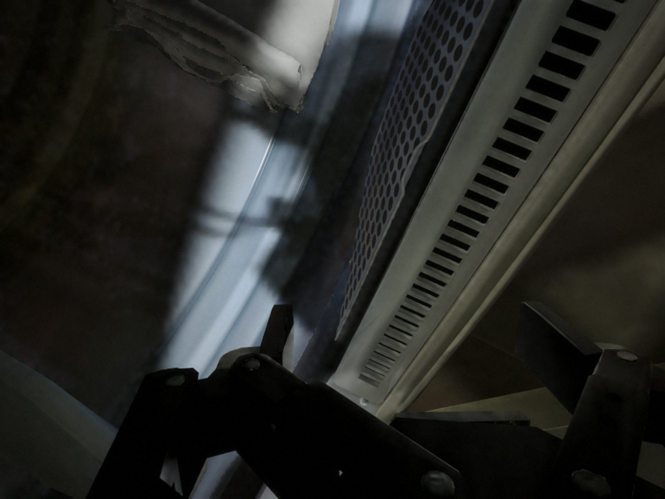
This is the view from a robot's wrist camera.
Q1. Please determine whether point column 380, row 215 is closer to the camera than point column 152, row 323. Yes or no?
A1. yes

Q2. Say which is nearer to the lens: point column 199, row 429 or point column 398, row 239.
A2. point column 199, row 429

Q3. Estimate depth: point column 40, row 93.
A3. ~46.9 cm

Q4. How far back from the lens is point column 545, row 28?
A4. ~15.2 cm

Q5. Depth of point column 167, row 182 from the viewer?
A5. ~44.8 cm

Q6. What distance is there between point column 199, row 429 and point column 380, row 215?
A6. ~17.6 cm

Q7. Measure how far point column 152, row 323 and point column 167, row 182 are from each other.
A7. ~14.9 cm

